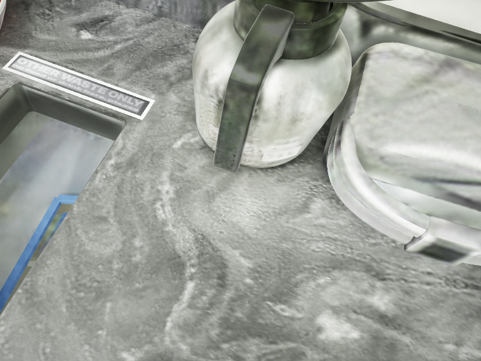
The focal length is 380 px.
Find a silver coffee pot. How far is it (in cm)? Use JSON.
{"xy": [280, 67], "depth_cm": 31.9}
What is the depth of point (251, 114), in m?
0.292
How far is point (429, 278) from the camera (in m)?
0.375
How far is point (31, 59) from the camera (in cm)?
46.5
